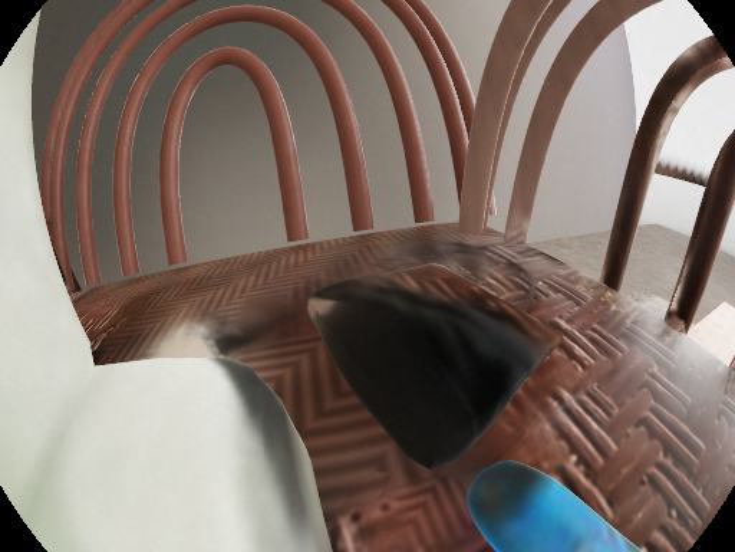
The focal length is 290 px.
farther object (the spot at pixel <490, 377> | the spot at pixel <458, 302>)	the spot at pixel <458, 302>
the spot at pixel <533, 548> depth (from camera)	33mm
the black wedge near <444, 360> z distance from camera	85mm
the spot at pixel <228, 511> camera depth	29mm
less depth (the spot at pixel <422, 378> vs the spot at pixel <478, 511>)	the spot at pixel <478, 511>
